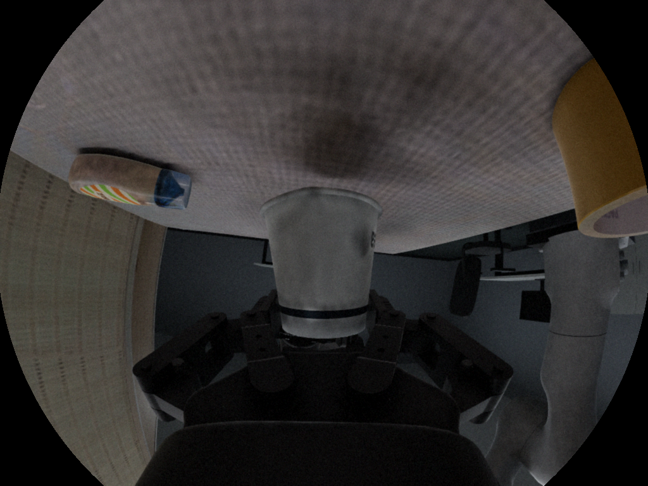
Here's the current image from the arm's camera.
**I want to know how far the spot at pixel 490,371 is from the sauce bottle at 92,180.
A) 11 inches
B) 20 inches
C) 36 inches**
A)

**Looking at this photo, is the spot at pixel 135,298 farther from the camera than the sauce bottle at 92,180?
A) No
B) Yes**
B)

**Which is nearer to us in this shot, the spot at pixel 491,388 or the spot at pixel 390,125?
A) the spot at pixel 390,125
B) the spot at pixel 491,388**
B)

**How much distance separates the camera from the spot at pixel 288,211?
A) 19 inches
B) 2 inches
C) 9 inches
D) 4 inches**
D)

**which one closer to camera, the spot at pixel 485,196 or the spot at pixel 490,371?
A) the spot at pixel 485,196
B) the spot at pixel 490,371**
B)

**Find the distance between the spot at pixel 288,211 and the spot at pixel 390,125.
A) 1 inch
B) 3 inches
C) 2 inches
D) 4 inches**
B)

